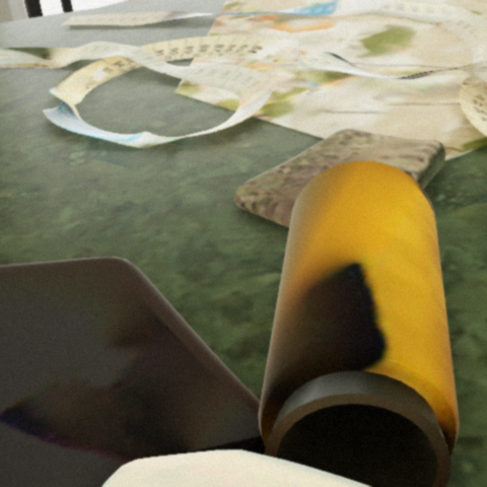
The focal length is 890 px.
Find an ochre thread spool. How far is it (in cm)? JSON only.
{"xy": [351, 380], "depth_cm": 20.4}
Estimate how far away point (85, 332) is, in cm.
26.9
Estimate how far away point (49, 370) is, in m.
0.257
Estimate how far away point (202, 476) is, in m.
0.188
